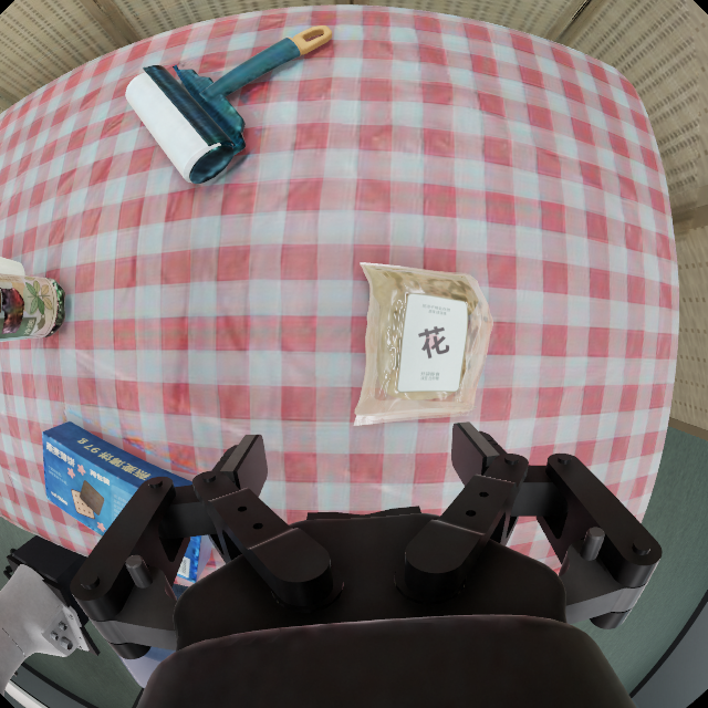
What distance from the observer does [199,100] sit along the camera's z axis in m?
0.240

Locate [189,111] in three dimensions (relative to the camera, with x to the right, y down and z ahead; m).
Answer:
(-0.146, -0.216, 0.222)

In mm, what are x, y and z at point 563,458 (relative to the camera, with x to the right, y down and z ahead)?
(69, 35, 93)

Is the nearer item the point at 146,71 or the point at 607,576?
the point at 607,576

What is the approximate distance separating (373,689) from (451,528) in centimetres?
5.0

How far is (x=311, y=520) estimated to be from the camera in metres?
0.081

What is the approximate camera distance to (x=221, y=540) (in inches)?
3.20

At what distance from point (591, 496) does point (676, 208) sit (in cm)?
61.8

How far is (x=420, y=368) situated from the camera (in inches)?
9.25

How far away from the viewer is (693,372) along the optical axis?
1.515 ft

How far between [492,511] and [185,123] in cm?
33.7

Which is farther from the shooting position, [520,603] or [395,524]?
[395,524]

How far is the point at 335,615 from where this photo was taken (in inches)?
1.96

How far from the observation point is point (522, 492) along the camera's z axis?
0.095 m

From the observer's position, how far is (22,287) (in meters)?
0.207

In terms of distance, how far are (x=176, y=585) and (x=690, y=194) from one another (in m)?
1.118

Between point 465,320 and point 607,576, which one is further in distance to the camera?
point 465,320

